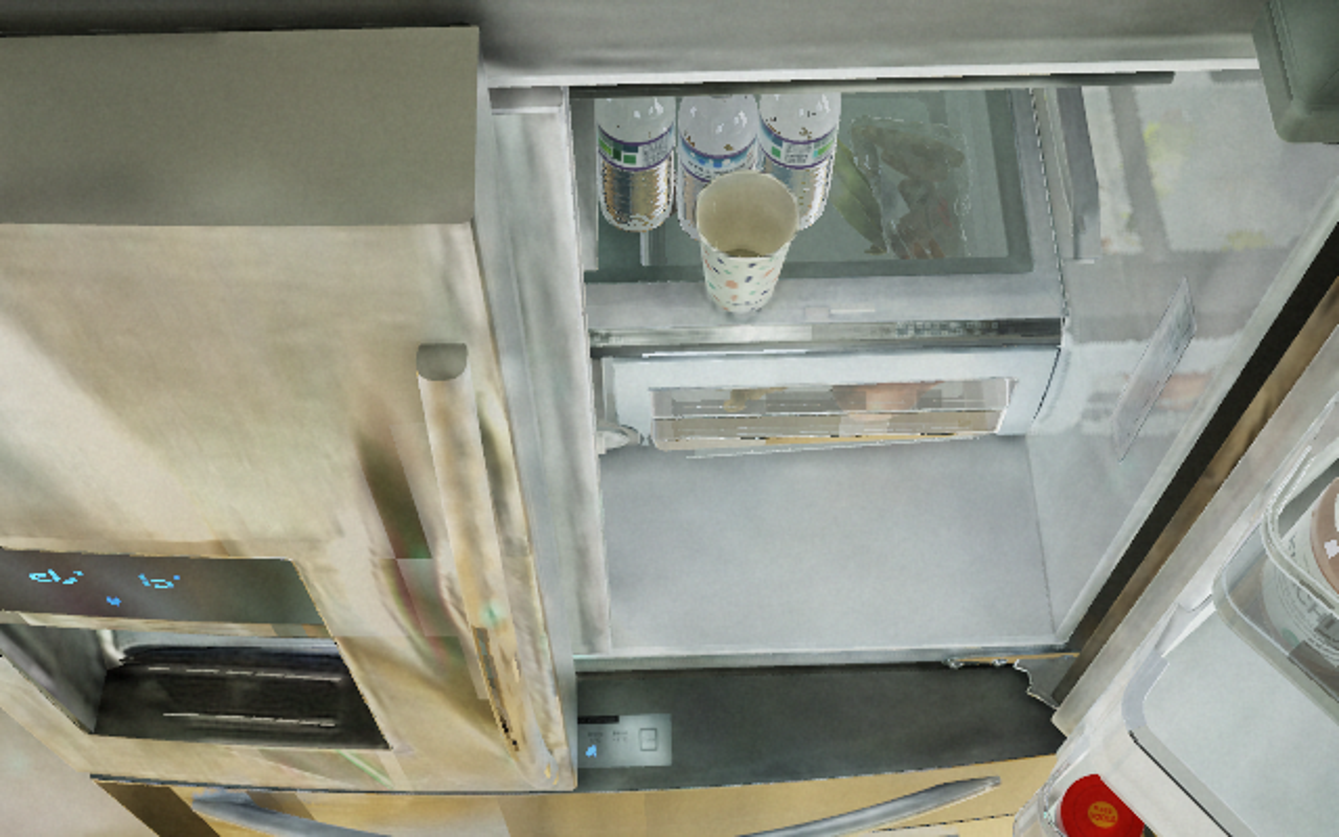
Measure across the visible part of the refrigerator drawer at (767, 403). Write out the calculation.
Actual span ≈ 38.2 cm
Endpoints: (615, 408), (1045, 396)
Span in the image = √((1045 - 615)² + (408 - 396)²) = 430 px
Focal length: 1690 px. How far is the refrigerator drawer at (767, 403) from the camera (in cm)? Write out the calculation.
Distance = focal length · actual span / span in the image = 1690 · 38.2 / 430 = 150.1 cm
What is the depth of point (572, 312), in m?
0.96
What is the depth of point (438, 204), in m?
0.68
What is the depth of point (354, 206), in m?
0.68
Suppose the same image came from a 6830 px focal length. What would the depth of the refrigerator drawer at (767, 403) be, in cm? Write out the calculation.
Distance = focal length · actual span / span in the image = 6830 · 38.2 / 430 = 606.8 cm
